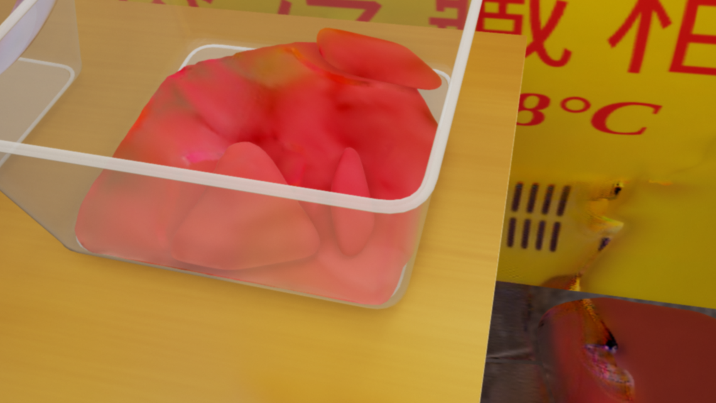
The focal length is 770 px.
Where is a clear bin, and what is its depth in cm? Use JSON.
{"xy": [141, 19], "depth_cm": 62.0}
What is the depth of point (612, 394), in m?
0.888
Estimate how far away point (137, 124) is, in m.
0.598
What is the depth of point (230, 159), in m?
0.507
